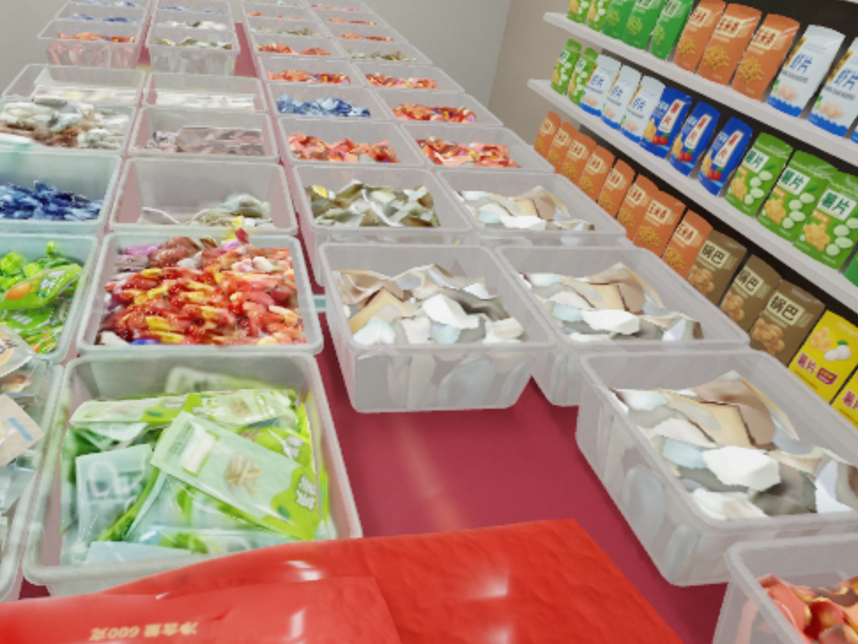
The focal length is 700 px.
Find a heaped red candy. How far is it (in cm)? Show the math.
Location: (197, 331)
Opposite edges: (168, 322), (237, 322)
Size in the image = 237 - 168 = 69 px
Real size ≈ 8.5 cm
Distance = focal length × real size / size in the image = 700 × 8.5 / 69 = 86.2 cm
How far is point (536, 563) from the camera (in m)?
0.556
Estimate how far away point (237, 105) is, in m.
1.813
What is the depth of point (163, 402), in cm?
77.0
